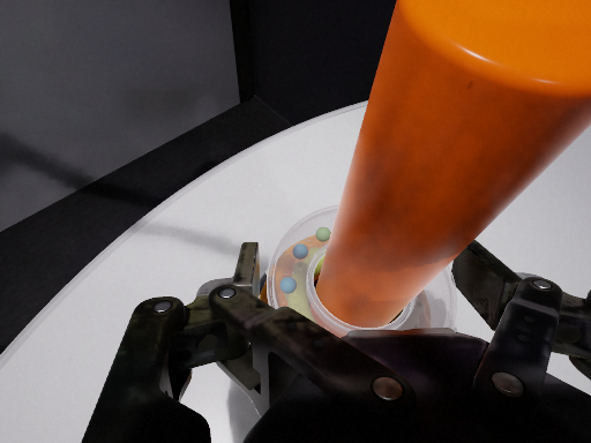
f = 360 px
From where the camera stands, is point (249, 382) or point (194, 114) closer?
Going with point (249, 382).

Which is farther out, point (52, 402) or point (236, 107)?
Point (236, 107) is the more distant one.

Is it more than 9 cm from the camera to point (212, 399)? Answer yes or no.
Yes.

